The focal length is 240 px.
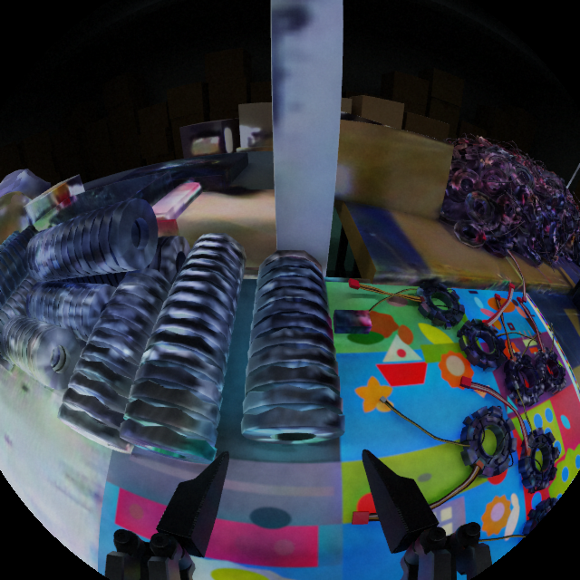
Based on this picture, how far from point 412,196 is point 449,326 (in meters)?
0.245

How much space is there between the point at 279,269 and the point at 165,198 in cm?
37.4

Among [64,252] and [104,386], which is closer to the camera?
[104,386]

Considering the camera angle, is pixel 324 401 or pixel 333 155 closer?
pixel 324 401

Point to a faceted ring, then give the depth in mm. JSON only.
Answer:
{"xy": [326, 422], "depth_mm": 102}

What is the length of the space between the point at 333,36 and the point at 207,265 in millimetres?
216

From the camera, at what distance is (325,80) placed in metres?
0.131

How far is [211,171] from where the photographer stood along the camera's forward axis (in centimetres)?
49.6

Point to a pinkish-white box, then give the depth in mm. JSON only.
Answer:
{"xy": [165, 207], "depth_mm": 371}

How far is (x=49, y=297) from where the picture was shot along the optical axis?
0.158 meters

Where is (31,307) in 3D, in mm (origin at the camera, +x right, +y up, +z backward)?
(-308, -21, -156)

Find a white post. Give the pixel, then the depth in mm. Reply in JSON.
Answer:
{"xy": [304, 44], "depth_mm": 110}

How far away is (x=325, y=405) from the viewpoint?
0.110 m

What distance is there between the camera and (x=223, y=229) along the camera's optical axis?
1.140 feet

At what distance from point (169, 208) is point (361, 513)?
1.549 ft

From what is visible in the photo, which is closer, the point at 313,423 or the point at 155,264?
the point at 313,423

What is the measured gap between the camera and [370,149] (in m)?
0.311

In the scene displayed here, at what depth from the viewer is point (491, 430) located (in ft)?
0.403

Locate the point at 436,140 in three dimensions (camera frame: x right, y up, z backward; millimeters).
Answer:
(229, 234, -266)

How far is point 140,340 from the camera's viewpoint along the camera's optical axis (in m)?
0.147
